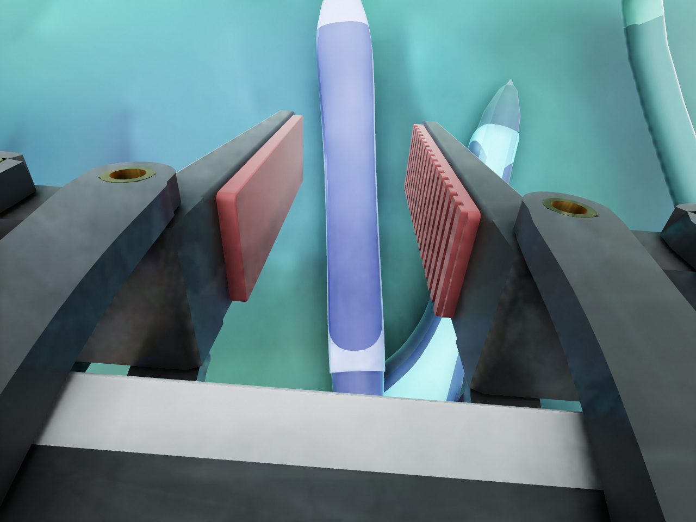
1. hey which is further back, the point at (372, 95) or the point at (210, 305)
point at (372, 95)
2. Please tell me the depth of the point at (337, 191) as seen from the camera. I need it in cm. Number only.
14.0
3. Depth reading at the point at (359, 51)? I need it in cm. Number only.
14.2
4. i need the depth for the point at (545, 355)
I need it in cm. Number only.
4.9
5. Estimate how far the point at (545, 355) lies from the point at (337, 191) in the physical scene. I need it in cm. Number only.
10.4
6. Camera distance of the point at (263, 262)? I need it in cm. Number only.
7.7
7. The point at (647, 60) — depth? I need it in cm. Number only.
9.3
